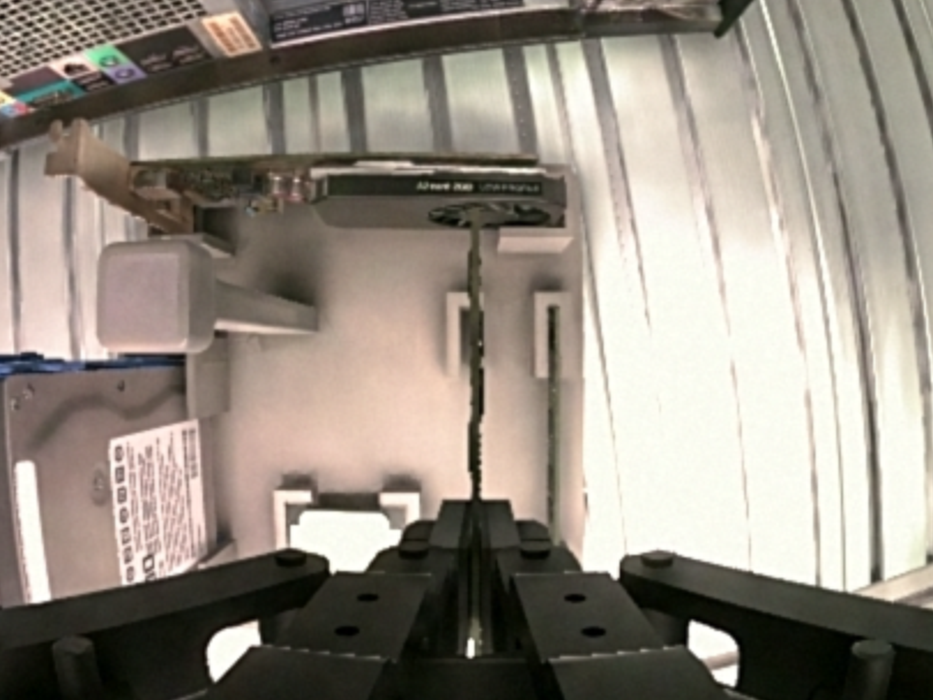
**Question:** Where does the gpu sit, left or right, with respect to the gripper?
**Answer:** Left

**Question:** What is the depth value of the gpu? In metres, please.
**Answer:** 0.242 m

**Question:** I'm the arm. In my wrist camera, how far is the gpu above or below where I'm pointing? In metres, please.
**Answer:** Up: 0.101 m

